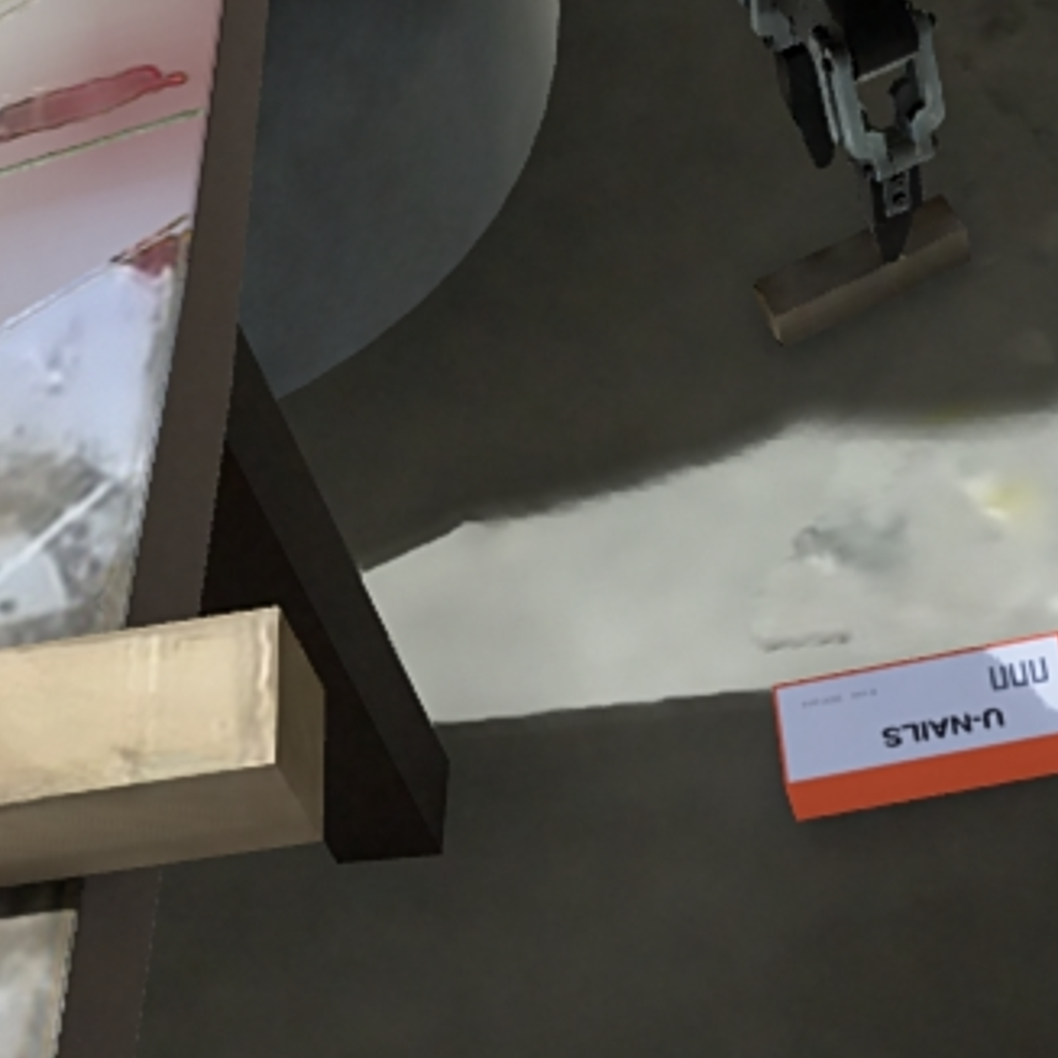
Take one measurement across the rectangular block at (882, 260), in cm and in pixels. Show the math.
Actual span ≈ 8.7 cm
Edge pixels: (763, 317), (963, 223)
Apparent span = sqrt((963 - 763)^2 + (317 - 223)^2) = 221 px
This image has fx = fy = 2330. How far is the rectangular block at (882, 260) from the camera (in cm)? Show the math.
Distance from the camera = focal length * actual span / apparent span = 2330 * 8.7 / 221 = 91.7 cm
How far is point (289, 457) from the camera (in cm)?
69.8
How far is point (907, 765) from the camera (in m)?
0.802
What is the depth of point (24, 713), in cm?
29.9
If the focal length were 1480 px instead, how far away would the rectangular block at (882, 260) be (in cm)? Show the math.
Distance from the camera = focal length * actual span / apparent span = 1480 * 8.7 / 221 = 58.3 cm
